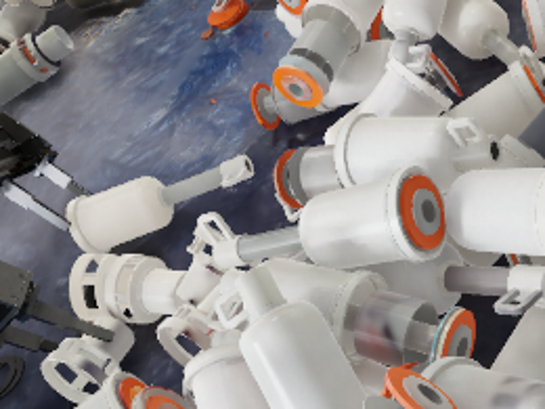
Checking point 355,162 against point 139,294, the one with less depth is point 355,162.
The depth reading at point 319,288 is sixty-nine centimetres.
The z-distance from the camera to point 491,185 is sixty-four centimetres.
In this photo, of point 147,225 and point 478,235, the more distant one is point 147,225.
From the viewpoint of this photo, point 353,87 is one hundred two centimetres away.
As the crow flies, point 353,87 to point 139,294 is thirty-six centimetres.
